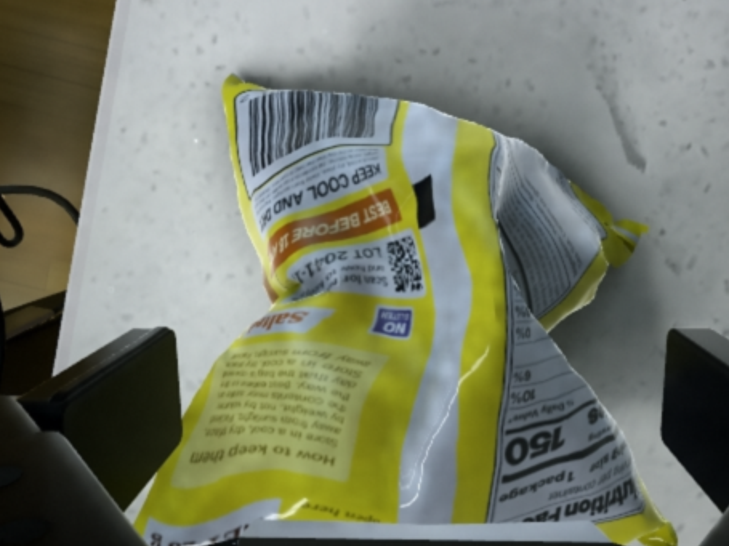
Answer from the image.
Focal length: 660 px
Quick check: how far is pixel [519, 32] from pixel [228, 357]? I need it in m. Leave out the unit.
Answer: 0.124
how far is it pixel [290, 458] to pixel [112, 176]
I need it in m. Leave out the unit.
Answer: 0.121
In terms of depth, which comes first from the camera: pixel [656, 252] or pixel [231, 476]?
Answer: pixel [231, 476]
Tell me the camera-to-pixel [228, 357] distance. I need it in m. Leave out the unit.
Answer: 0.147
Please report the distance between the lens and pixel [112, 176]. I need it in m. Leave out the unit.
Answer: 0.208
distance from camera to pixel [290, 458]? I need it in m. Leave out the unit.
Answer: 0.128
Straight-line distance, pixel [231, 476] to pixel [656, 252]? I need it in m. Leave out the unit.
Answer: 0.141
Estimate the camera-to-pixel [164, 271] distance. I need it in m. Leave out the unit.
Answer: 0.212
